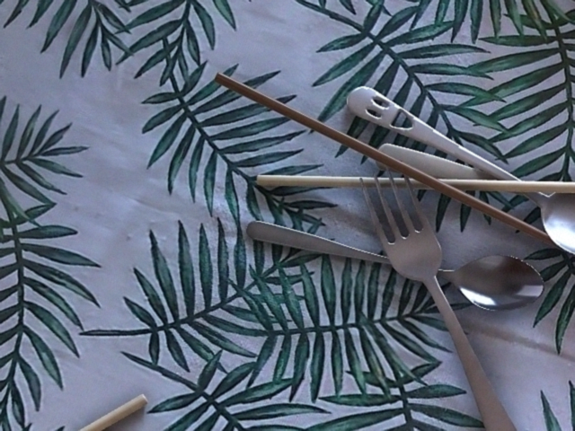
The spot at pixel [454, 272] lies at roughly 110 centimeters from the camera.
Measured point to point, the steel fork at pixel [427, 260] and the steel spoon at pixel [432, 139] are 7 centimeters apart.
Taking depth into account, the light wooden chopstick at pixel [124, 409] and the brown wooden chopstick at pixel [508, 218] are 22 centimeters apart.
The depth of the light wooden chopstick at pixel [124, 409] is 108 centimeters.
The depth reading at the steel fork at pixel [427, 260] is 110 centimeters.
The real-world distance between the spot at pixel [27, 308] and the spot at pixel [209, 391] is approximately 10 centimeters.
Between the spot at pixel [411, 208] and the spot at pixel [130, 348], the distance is 16 centimeters.
